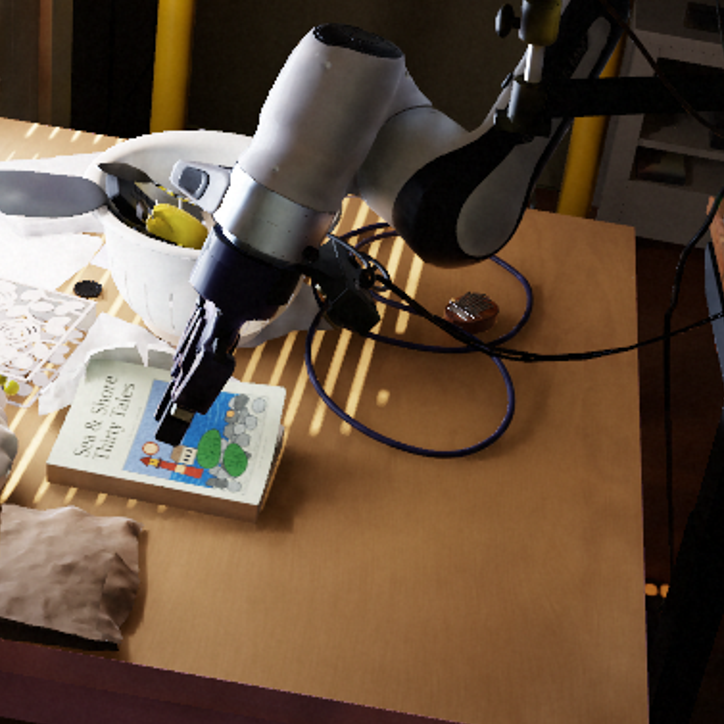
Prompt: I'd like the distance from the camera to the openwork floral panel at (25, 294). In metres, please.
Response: 1.59 meters.

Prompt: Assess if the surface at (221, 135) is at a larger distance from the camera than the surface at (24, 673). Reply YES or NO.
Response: YES.

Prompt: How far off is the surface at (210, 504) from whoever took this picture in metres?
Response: 1.39 meters.

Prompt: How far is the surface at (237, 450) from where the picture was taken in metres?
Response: 1.43 meters.

